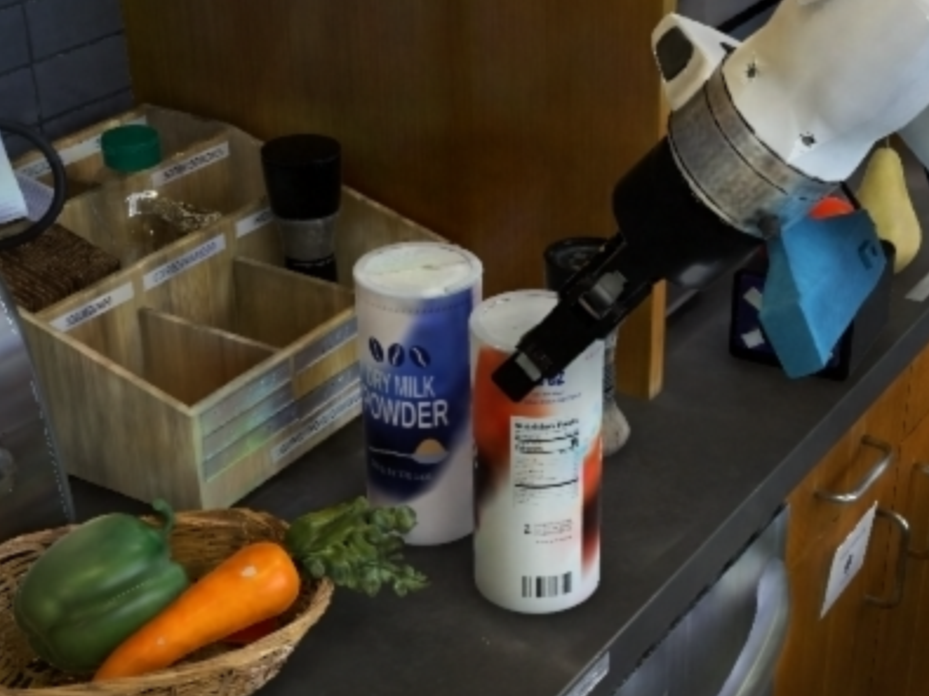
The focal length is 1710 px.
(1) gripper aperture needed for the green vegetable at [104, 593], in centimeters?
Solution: Around 6.6 cm.
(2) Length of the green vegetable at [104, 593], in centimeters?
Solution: Around 11.1 cm.
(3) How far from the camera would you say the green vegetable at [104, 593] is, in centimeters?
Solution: Around 91.7 cm.
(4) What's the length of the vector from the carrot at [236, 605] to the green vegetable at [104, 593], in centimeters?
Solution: Around 6.9 cm.
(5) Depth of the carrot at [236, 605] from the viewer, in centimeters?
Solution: Around 92.8 cm.
